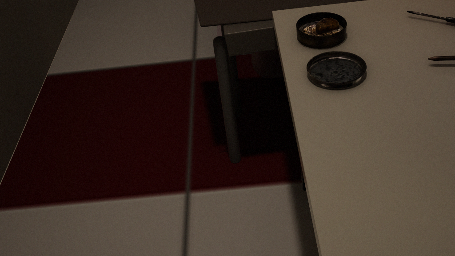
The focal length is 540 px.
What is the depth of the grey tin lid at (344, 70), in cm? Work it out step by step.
Actual span ≈ 7.0 cm
Opposite edges: (307, 70), (366, 70)
Apparent span = 366 - 307 = 59 px
Depth = focal length · actual span / apparent span = 540 · 7.0 / 59 = 64.1 cm
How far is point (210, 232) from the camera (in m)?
0.910
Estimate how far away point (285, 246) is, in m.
0.872
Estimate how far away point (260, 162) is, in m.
1.030
